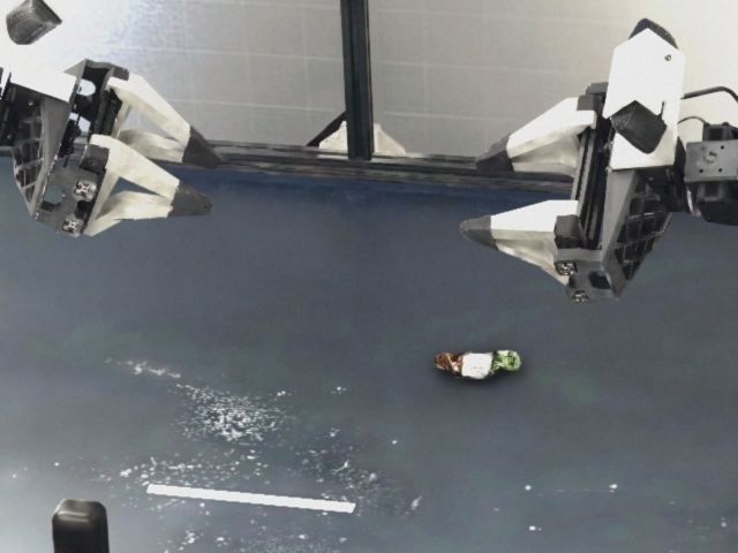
the candy located at <477, 365> range from camera - 1.60 m
the spot at pixel <466, 371> range from camera - 1.60 m
the spot at pixel <317, 356> range from camera - 1.63 m
the spot at pixel <554, 434> range from camera - 1.55 m
the spot at pixel <703, 283> range from camera - 1.69 m
the spot at pixel <447, 513> range from camera - 1.48 m
the spot at pixel <126, 523> range from camera - 1.49 m
